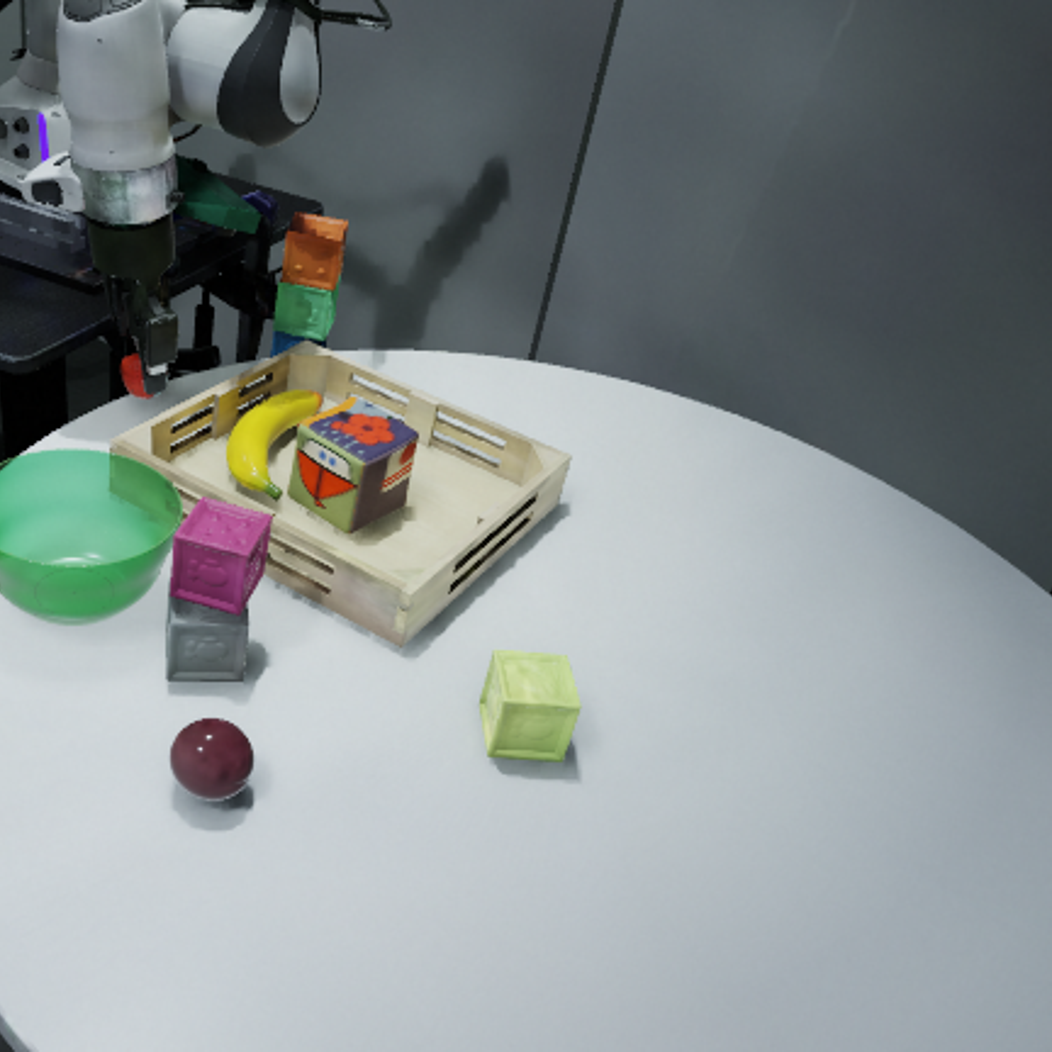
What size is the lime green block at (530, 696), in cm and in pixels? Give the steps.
True span ≈ 7.4 cm
Edge pixels: (526, 759), (534, 653)
Span in pixels = √((534 - 526)² + (759 - 653)²) = 106 px
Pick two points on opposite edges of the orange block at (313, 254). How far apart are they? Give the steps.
True span ≈ 7.3 cm
Edge pixels: (307, 287), (320, 217)
Span in pixels = √((320 - 307)² + (287 - 217)²) = 71 px
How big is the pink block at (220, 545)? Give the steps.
True span ≈ 7.4 cm
Edge pixels: (204, 606), (232, 504)
Span in pixels = √((232 - 204)² + (606 - 504)²) = 106 px
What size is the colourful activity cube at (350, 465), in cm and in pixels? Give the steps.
True span ≈ 11.5 cm
Edge pixels: (338, 530), (364, 401)
Span in pixels = √((364 - 338)² + (530 - 401)²) = 132 px
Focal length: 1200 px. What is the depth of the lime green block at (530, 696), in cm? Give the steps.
Distance = focal length · true span / span in pixels = 1200 · 7.4 / 106 = 83.8 cm
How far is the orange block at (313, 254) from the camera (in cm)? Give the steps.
Distance = focal length · true span / span in pixels = 1200 · 7.3 / 71 = 123.4 cm
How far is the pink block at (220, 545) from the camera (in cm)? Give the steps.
Distance = focal length · true span / span in pixels = 1200 · 7.4 / 106 = 83.8 cm
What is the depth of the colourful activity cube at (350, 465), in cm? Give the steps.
Distance = focal length · true span / span in pixels = 1200 · 11.5 / 132 = 104.5 cm
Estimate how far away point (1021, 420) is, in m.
1.96
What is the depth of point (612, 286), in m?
2.18
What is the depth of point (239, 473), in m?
1.04
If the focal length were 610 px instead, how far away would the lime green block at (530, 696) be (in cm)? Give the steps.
Distance = focal length · true span / span in pixels = 610 · 7.4 / 106 = 42.6 cm
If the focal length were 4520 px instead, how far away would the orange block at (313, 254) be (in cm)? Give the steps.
Distance = focal length · true span / span in pixels = 4520 · 7.3 / 71 = 464.7 cm
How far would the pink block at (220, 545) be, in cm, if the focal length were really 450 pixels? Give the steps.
Distance = focal length · true span / span in pixels = 450 · 7.4 / 106 = 31.4 cm
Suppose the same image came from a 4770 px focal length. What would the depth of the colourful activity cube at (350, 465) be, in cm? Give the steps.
Distance = focal length · true span / span in pixels = 4770 · 11.5 / 132 = 415.6 cm
